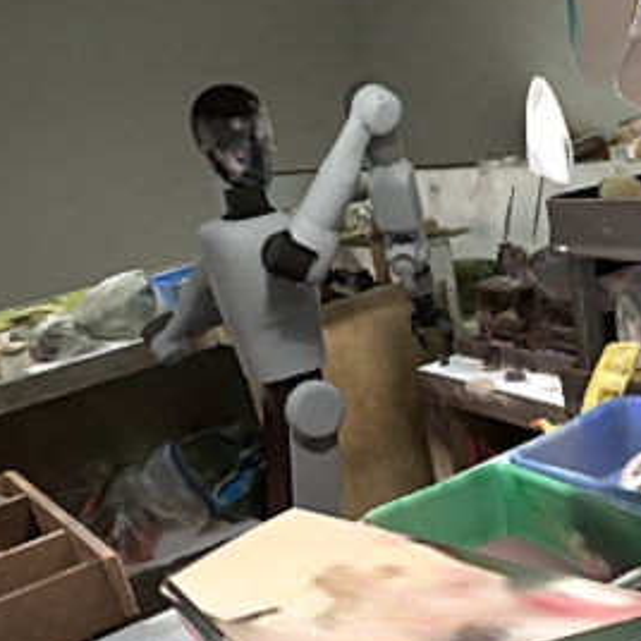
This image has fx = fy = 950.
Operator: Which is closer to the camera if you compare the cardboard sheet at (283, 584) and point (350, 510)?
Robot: The cardboard sheet at (283, 584) is closest.
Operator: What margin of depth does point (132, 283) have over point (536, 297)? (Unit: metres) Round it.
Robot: It's 1.2 m deeper.
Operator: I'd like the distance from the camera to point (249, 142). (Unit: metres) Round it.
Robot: The camera is 2.2 m from point (249, 142).
